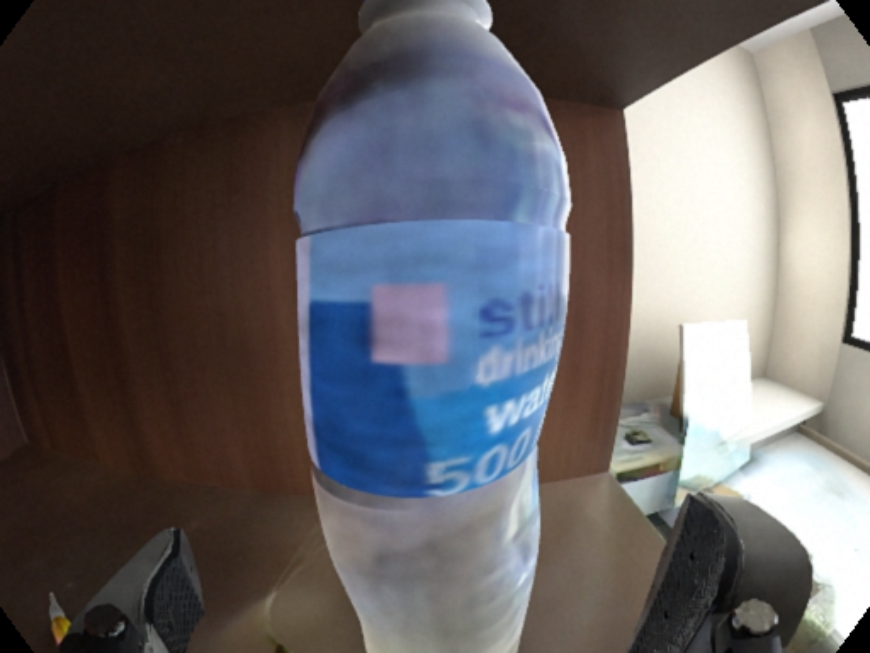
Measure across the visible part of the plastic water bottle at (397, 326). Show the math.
Actual span ≈ 4.5 cm
Opposite edges: (299, 326), (563, 326)
Span in pixels = 563 − 299 = 264 px
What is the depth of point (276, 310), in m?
0.193
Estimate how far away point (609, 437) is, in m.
0.224
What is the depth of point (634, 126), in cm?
118.7
